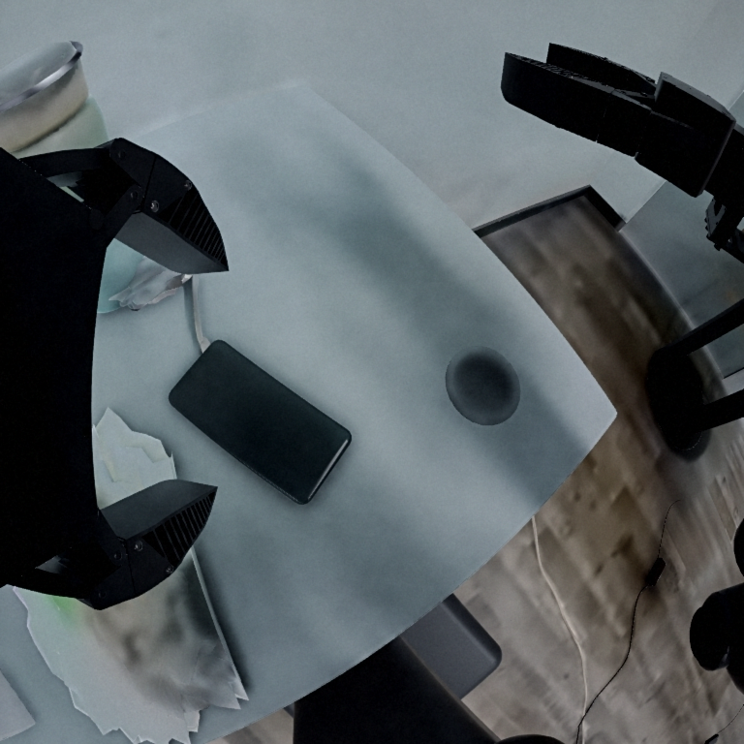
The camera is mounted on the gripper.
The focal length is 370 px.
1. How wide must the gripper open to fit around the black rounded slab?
6.4 centimeters
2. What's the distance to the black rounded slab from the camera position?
25.3 centimeters
